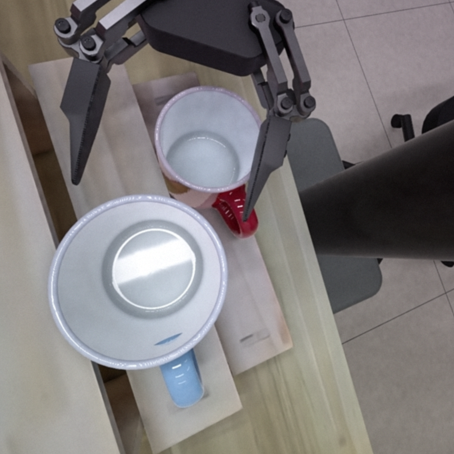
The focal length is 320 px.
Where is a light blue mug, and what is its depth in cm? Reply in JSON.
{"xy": [127, 314], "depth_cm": 22.1}
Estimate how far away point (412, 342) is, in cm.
122.0
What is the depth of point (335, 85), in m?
1.312
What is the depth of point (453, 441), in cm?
119.9
